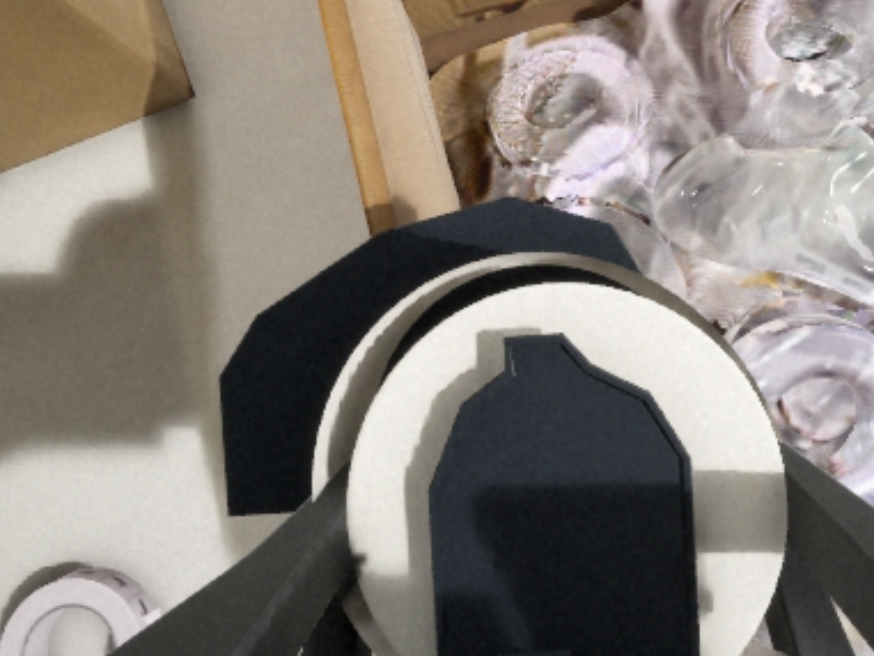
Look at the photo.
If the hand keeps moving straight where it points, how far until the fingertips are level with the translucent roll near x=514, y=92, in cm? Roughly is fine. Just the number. 20
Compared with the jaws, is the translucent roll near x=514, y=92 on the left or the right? left
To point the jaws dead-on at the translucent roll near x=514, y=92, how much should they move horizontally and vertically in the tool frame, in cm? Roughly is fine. 1 left, 1 up
